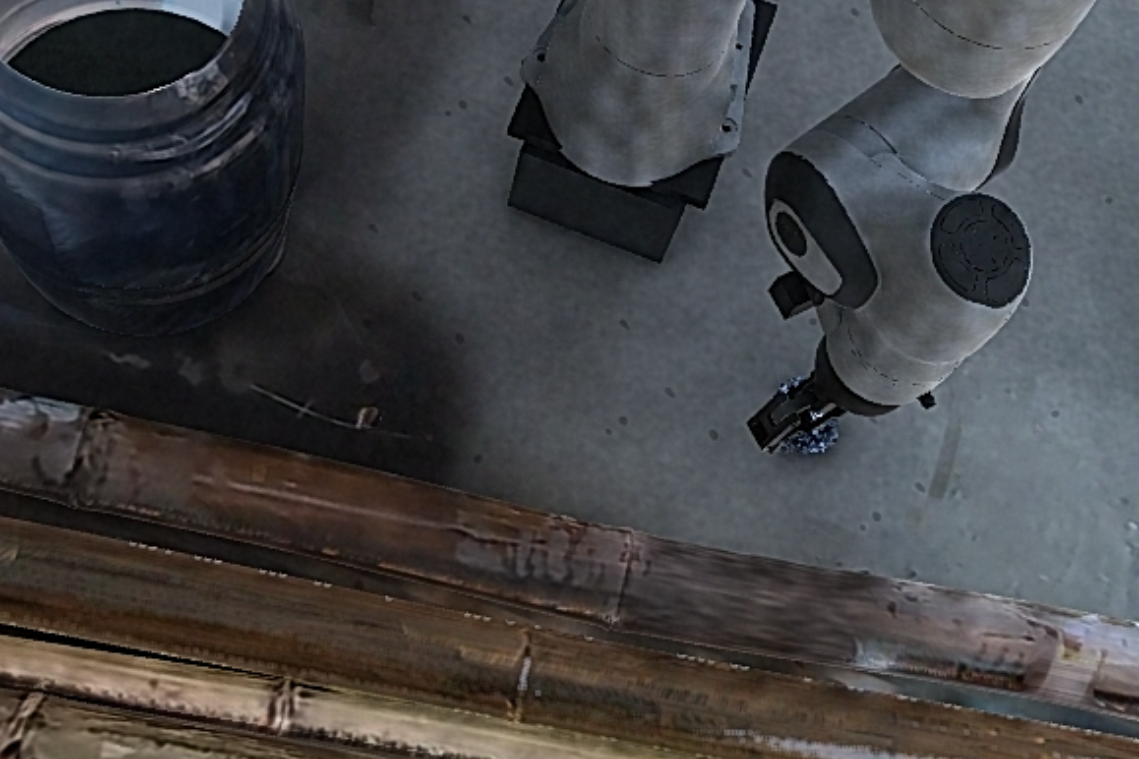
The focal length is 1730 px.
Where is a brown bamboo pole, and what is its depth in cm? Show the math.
Location: (667, 710)
Edge pixels: (598, 737), (617, 643)
Apparent size = √((617 - 598)² + (737 - 643)²) = 96 px
Physical size ≈ 7.0 cm
Depth = focal length · physical size / apparent size = 1730 · 7.0 / 96 = 126.1 cm
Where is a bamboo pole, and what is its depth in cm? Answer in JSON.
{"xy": [28, 724], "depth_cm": 120.0}
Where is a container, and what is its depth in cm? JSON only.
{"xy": [148, 50], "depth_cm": 130.3}
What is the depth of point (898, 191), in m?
1.06
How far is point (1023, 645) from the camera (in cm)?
133.1
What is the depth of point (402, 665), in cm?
124.3
